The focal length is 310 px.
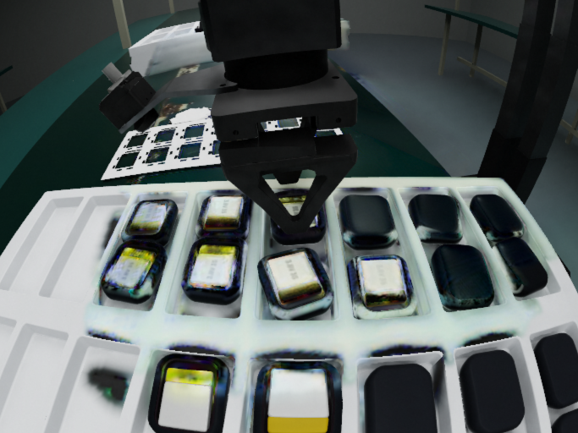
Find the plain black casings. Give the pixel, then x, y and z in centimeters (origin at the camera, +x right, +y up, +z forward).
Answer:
[390,397], at (5.2, -9.0, 13.2)

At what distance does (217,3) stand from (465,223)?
22.7cm

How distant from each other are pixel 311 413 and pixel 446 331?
0.089 meters

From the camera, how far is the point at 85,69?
0.782 meters

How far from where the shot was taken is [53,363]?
14.9cm

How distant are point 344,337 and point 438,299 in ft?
0.211

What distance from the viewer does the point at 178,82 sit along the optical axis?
158 millimetres

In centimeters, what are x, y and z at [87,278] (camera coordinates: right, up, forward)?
(-15.5, -4.9, 20.2)

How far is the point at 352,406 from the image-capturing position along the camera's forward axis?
0.131m

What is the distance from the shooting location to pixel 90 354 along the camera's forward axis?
0.158 metres

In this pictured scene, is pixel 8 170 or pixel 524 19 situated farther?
pixel 524 19

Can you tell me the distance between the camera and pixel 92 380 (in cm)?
14.5

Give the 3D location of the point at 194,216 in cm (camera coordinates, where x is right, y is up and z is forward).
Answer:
(-7.6, 0.0, 24.1)

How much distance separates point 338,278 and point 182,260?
0.352ft

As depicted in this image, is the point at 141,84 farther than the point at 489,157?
No

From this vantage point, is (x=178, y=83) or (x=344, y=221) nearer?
(x=178, y=83)

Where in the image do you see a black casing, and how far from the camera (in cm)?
(293, 274), 18.9 cm

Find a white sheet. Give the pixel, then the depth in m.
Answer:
[147, 144], 0.354 m

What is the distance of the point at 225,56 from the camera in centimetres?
11.7

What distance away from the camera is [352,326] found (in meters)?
0.164
